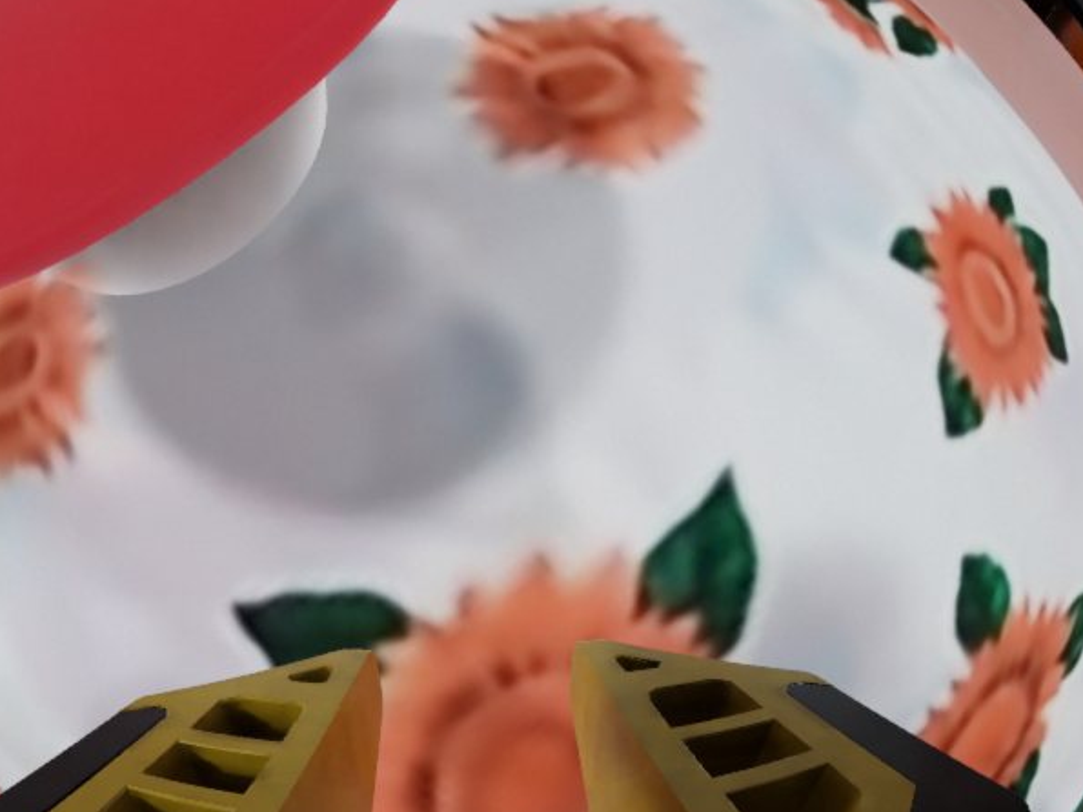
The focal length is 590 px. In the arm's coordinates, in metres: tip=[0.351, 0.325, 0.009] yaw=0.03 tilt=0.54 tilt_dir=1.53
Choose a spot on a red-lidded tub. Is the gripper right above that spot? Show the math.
Red-lidded tub: at (55, 13)
Spot straight below the gripper: (468, 632)
Error right in the picture ~ -0.061 m
Error up in the picture ~ 0.095 m
Picture right, in the arm's axes = (cos(yaw), sin(yaw)) = (cos(0.03), sin(0.03)) = (1.000, 0.030)
Picture up, in the arm's axes = (-sin(yaw), cos(yaw)) = (-0.030, 1.000)
Move = error right * picture right + error up * picture up = -0.061 * (1.000, 0.030) + 0.095 * (-0.030, 1.000) = (-0.064, 0.093) m
New position = tip + move = (0.351, 0.325) + (-0.064, 0.093) = (0.287, 0.418) m
Length of the move = sqrt((-0.064)**2 + 0.093**2) = 0.113 m
Lined up (within 0.02 m)? 0.113 >= 0.02, so no
